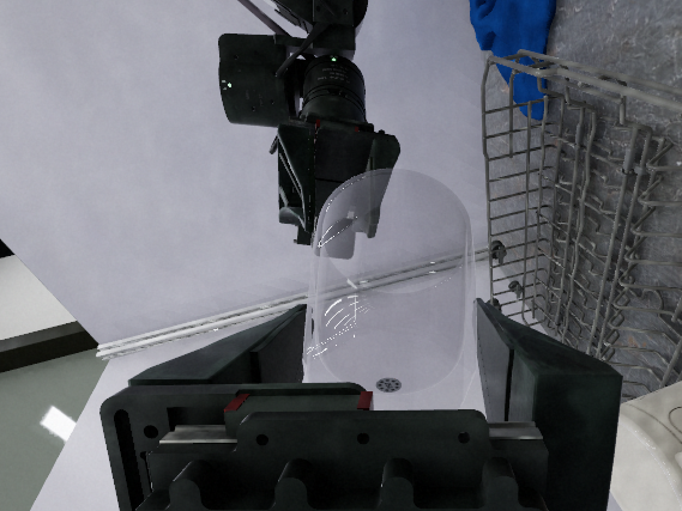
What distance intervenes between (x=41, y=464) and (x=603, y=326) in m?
1.227

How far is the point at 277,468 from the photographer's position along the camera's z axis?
0.250 ft

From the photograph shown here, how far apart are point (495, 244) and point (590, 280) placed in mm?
155

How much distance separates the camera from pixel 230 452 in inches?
3.06

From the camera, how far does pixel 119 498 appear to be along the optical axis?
9.8 cm

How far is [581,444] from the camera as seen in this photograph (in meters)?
0.080

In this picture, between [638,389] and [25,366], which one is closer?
[638,389]

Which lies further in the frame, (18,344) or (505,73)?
(18,344)

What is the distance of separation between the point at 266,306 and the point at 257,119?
2.118ft

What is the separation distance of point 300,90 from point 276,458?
1.281 feet

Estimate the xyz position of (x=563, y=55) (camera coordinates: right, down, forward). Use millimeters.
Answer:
(265, -228, 420)

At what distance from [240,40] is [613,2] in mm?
334

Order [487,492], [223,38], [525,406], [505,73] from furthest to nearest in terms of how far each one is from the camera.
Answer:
1. [505,73]
2. [223,38]
3. [525,406]
4. [487,492]

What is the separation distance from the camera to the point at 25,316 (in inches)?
58.31

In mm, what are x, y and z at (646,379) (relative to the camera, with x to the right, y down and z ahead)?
(360, 147, 363)

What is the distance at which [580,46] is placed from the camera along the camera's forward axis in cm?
38.6

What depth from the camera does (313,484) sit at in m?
0.074

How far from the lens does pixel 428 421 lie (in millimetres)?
69

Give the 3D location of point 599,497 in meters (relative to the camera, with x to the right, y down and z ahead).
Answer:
(0.068, 0.063, 0.080)

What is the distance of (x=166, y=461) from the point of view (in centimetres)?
8.1

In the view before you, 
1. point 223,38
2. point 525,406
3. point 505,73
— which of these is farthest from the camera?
point 505,73

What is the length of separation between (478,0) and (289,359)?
63.3cm
